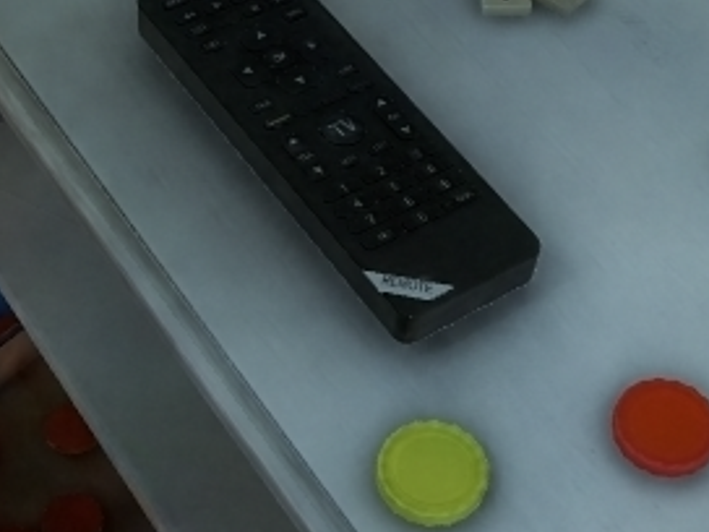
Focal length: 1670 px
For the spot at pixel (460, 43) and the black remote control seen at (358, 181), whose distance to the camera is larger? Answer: the spot at pixel (460, 43)
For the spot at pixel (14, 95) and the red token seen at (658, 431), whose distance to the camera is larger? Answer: the spot at pixel (14, 95)
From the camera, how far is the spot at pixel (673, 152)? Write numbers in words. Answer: five hundred seventy-four millimetres
